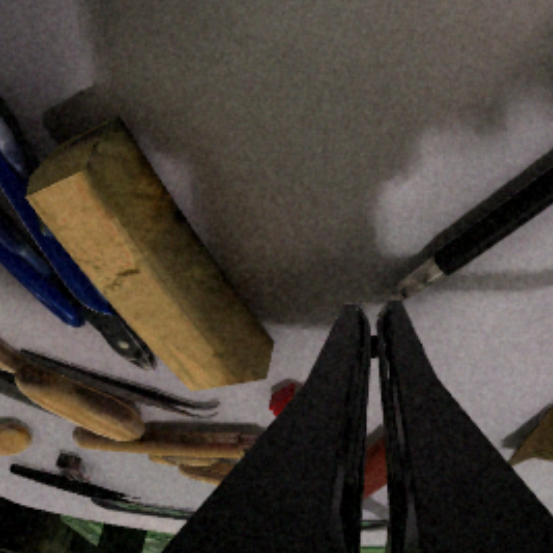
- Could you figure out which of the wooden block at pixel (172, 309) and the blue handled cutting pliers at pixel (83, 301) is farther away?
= blue handled cutting pliers
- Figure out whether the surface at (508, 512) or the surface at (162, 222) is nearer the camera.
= surface at (508, 512)
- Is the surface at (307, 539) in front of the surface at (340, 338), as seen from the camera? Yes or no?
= yes
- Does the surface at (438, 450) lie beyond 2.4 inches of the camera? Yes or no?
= yes
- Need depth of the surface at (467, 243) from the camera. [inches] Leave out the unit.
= 5.8
